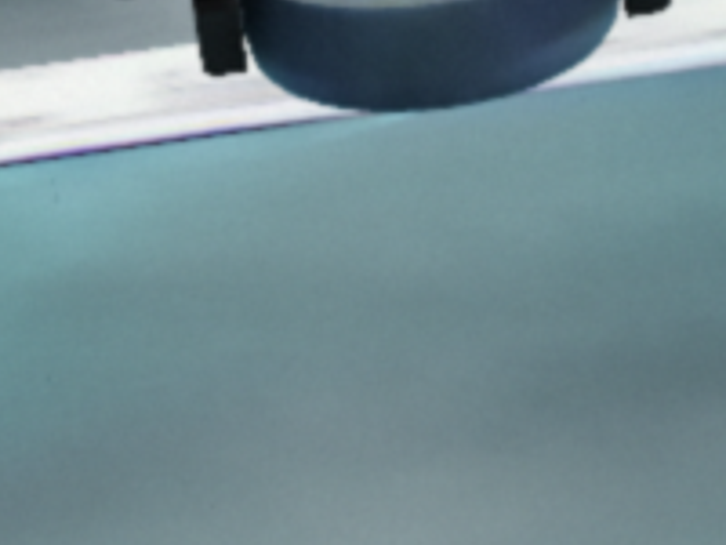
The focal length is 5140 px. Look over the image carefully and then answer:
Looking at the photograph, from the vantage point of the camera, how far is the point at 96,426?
873mm

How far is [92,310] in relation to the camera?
3.013 ft

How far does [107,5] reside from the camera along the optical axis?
1.093 metres

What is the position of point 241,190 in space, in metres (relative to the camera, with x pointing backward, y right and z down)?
(-0.960, -0.023, -0.015)

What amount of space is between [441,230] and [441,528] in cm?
12.1

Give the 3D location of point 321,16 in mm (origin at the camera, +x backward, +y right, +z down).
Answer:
(-846, -7, -42)

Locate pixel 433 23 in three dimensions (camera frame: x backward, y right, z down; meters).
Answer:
(-0.841, 0.012, -0.041)

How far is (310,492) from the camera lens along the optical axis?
83.8 cm

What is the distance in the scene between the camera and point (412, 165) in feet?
3.152

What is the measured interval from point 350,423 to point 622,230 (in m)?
0.083

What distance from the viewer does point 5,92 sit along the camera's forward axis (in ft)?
3.342

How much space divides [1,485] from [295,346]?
2.52 inches

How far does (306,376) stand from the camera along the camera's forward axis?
2.887 feet

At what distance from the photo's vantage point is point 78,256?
942 mm

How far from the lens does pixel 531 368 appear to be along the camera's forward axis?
87.0cm

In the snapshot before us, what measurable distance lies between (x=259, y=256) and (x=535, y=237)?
1.99 inches
